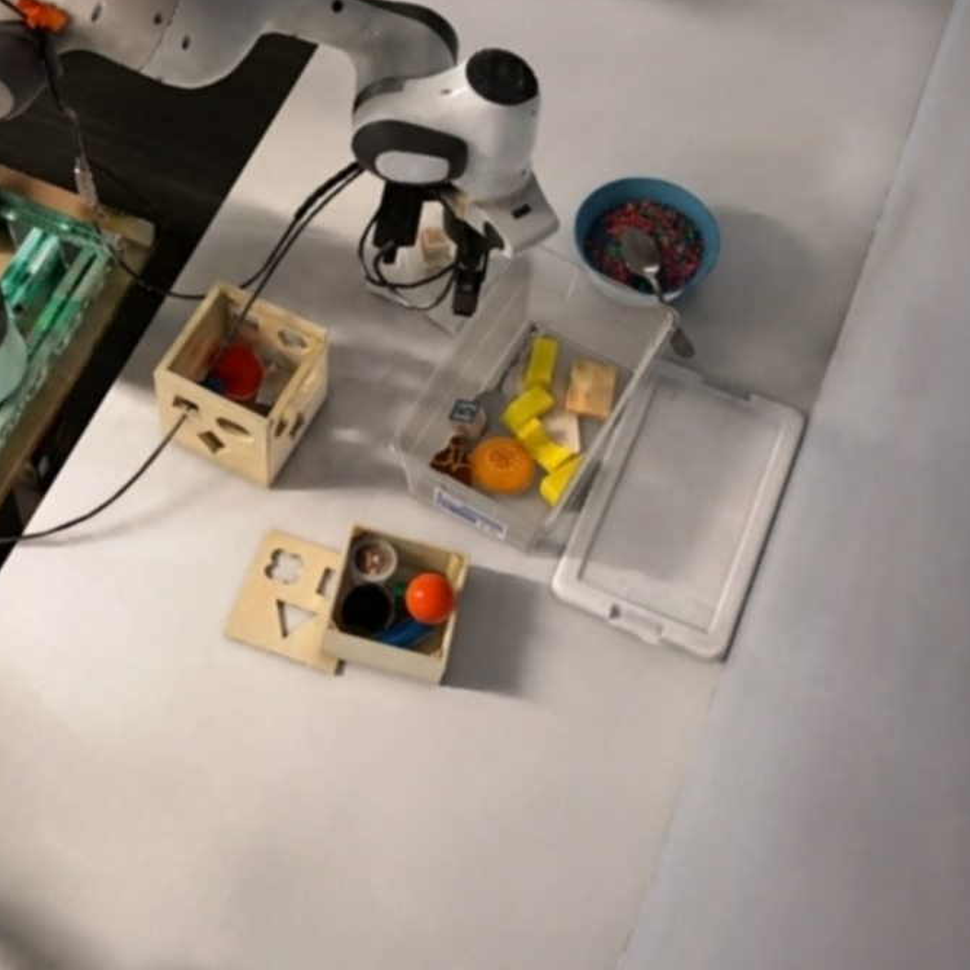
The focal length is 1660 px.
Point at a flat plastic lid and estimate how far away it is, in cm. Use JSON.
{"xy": [646, 486], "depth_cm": 187.4}
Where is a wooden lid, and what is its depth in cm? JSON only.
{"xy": [255, 604], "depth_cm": 179.4}
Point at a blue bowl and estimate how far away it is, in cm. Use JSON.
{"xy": [583, 218], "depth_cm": 201.3}
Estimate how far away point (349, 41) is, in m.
1.608
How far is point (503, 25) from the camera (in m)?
2.237
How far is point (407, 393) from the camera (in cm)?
194.1
